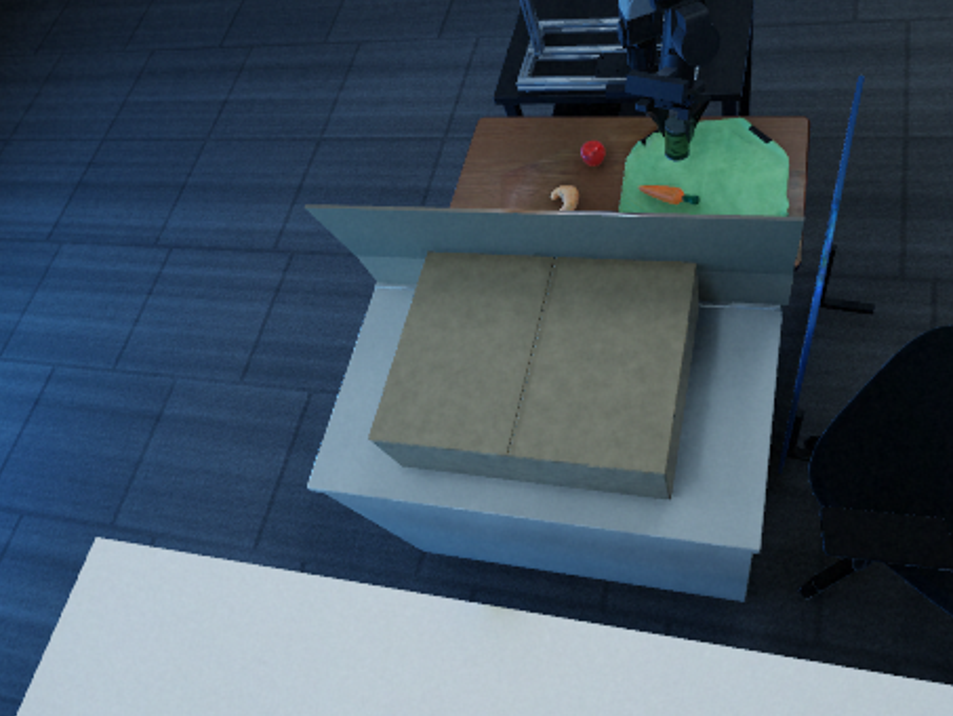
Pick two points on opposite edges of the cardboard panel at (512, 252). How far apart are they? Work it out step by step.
Real size ≈ 82.0 cm
Opposite edges: (349, 248), (794, 260)
Size in the image = √((794 - 349)² + (260 - 248)²) = 445 px
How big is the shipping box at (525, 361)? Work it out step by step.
Real size ≈ 51.0 cm
Opposite edges: (397, 345), (687, 382)
Size in the image = √((687 - 397)² + (382 - 345)²) = 292 px
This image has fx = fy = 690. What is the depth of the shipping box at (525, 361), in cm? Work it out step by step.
Depth = focal length · real size / size in the image = 690 · 51.0 / 292 = 120.5 cm
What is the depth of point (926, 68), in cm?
215.4
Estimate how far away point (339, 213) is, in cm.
120.3
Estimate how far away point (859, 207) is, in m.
2.003
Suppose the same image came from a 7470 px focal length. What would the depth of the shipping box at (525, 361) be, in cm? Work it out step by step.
Depth = focal length · real size / size in the image = 7470 · 51.0 / 292 = 1304.7 cm
